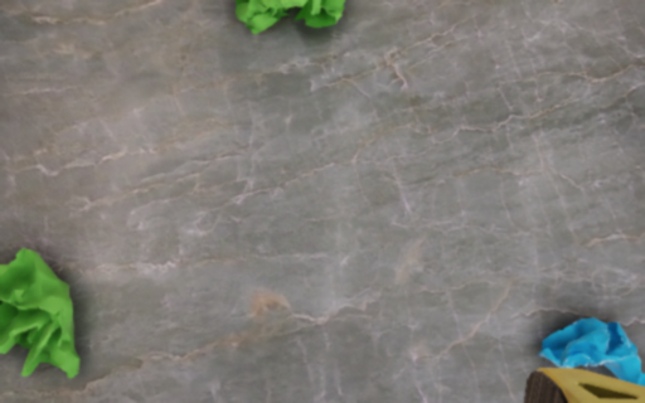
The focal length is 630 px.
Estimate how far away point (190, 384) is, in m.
0.315
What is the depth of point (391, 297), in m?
0.319
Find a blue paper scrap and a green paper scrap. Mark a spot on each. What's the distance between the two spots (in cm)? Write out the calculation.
Blue paper scrap: pixel (572, 348), depth: about 29.0 cm
Green paper scrap: pixel (43, 311), depth: about 29.9 cm
Offset in the image plane: about 24.8 cm
Depth offset = 29.9 - 29.0 = 0.9 cm
Straight-line distance = sqrt(offset in the image plane^2 + depth offset^2) = sqrt(24.8^2 + 0.9^2) = 24.8 cm
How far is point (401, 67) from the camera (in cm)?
33.3
